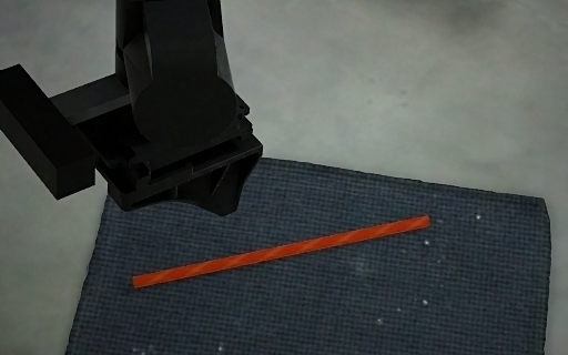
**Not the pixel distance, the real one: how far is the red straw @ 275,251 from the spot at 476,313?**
~0.15 m

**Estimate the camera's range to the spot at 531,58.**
~1.41 m

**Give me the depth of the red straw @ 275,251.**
~1.28 m

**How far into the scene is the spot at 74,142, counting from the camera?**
~1.00 m

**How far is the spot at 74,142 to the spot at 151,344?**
~0.28 m

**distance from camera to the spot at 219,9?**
~0.97 m

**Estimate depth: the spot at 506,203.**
~1.33 m

